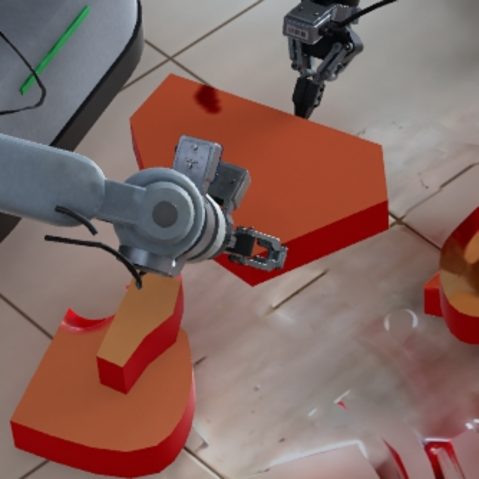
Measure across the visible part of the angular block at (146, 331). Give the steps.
True span ≈ 7.5 cm
Edge pixels: (114, 316), (172, 344)
Apparent span = √((172 − 114)² + (344 − 316)²) = 64 px
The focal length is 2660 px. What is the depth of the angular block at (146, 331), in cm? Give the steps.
Depth = focal length × true span ÷ apparent span = 2660 × 7.5 ÷ 64 = 311.7 cm
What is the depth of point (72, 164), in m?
2.661
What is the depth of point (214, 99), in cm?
314.2
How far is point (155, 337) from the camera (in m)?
2.968
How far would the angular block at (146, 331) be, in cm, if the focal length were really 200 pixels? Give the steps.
Depth = focal length × true span ÷ apparent span = 200 × 7.5 ÷ 64 = 23.4 cm
